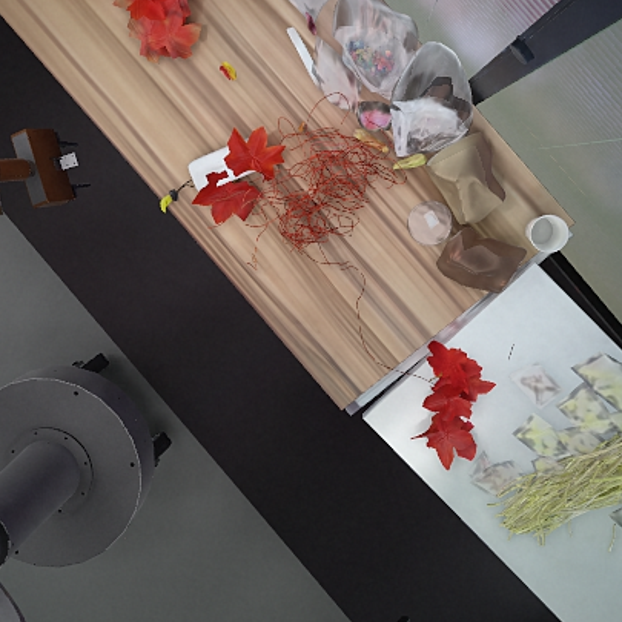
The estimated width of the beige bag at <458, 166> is 0.11 m.
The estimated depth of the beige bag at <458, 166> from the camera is 1.49 m.
